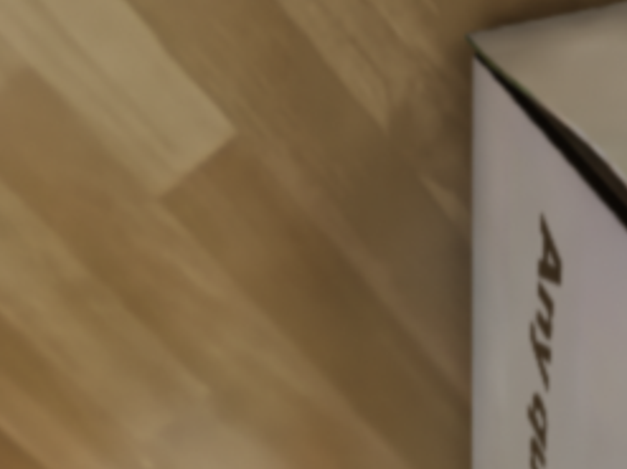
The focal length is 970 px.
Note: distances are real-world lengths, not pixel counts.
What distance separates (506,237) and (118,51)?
3.88 inches

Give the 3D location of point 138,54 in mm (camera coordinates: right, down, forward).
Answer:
(-41, -42, 227)

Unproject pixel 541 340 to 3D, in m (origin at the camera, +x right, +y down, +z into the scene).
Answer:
(0.046, 0.022, 0.204)

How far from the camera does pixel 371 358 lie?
0.272m

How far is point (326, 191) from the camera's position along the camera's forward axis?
0.814 ft

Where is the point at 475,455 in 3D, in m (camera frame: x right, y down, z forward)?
(0.047, 0.064, 0.284)

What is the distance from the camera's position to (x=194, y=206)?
0.246 meters

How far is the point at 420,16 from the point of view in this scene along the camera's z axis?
23.2 cm

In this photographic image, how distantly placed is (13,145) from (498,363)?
5.14 inches

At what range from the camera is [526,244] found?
0.682 feet

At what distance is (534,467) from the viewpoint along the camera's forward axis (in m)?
0.220

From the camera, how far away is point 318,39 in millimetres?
231

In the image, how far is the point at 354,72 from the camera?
0.236 metres

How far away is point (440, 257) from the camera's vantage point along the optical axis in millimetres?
260

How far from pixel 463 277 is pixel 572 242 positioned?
0.283ft
